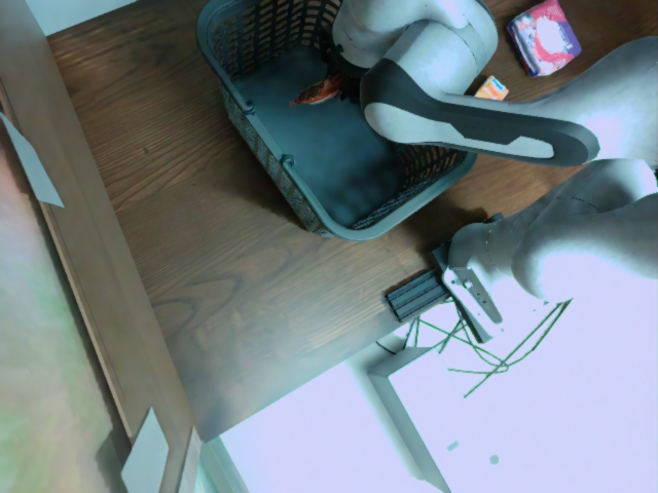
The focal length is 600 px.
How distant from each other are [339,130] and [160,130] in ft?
1.132

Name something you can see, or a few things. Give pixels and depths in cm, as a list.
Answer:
- grey plastic basket [355,196]: 116.0 cm
- chocolate wafer bar [326,89]: 89.8 cm

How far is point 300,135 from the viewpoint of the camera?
1.160 m

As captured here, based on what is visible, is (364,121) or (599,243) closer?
(599,243)

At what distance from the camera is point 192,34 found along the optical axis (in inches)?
46.51

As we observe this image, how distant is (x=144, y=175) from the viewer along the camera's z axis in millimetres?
1119

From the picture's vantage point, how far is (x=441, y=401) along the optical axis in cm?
166.7

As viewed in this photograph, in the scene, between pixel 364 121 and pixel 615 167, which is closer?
pixel 615 167

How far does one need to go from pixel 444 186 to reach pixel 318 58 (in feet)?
1.437

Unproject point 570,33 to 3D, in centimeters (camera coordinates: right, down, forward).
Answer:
(51.9, -45.9, 128.1)

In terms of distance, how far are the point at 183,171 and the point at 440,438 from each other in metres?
1.032

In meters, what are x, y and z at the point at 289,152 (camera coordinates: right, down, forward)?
(-0.076, -0.182, 1.150)

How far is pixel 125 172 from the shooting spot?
3.653ft

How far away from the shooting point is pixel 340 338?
1.138 meters

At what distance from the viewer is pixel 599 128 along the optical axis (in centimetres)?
53.0

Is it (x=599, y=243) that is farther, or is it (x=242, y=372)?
(x=242, y=372)

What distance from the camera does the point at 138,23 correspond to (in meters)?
1.164

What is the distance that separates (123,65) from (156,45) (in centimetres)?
7.5
